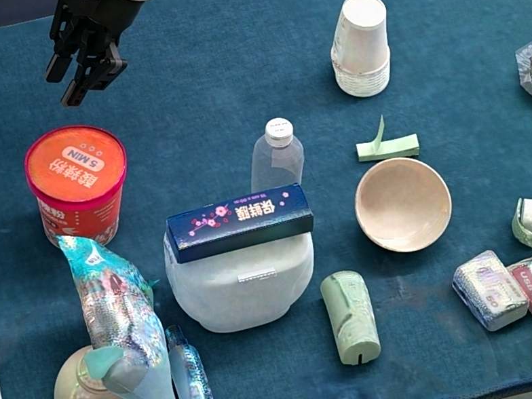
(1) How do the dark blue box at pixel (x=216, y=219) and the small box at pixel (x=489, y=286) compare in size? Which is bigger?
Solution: The dark blue box.
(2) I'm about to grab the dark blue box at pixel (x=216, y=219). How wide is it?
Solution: ~0.06 m.
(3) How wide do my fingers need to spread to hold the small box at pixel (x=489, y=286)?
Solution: ~0.06 m.
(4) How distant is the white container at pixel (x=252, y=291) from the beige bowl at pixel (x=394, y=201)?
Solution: ~0.25 m.
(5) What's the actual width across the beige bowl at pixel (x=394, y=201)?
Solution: ~0.12 m.
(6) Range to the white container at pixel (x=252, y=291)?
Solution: ~2.95 m.
